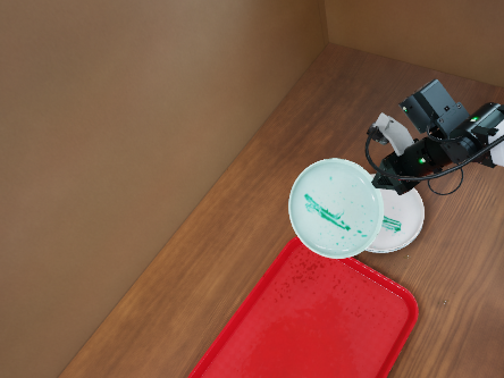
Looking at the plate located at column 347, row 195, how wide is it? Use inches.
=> about 7.2 in
